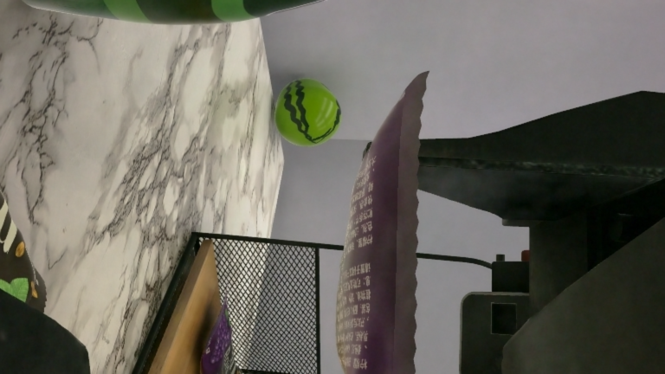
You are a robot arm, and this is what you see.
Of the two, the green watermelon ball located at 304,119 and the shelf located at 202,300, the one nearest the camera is the shelf.
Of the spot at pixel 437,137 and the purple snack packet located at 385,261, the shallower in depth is the purple snack packet located at 385,261.
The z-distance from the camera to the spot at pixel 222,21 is 253 millimeters.
